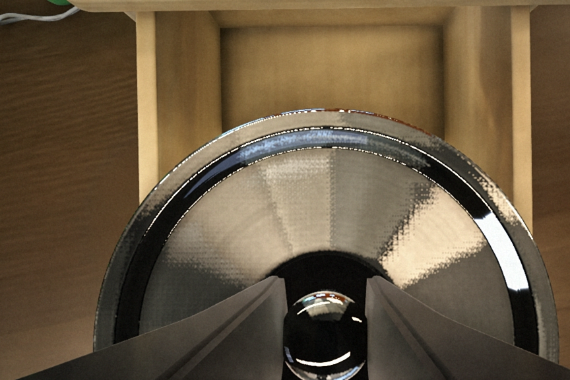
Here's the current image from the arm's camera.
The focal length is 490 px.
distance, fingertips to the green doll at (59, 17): 8.4 inches.
